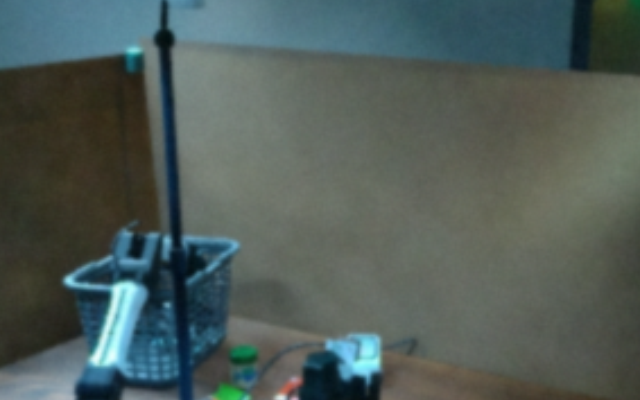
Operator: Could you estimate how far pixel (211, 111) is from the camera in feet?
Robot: 8.1 ft
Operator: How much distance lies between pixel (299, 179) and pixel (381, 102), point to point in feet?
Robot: 1.1 ft
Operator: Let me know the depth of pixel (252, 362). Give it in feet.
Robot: 6.8 ft
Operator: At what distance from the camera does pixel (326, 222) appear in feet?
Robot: 7.6 ft
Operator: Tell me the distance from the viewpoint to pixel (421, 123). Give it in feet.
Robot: 6.9 ft
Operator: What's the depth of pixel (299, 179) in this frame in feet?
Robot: 7.7 ft
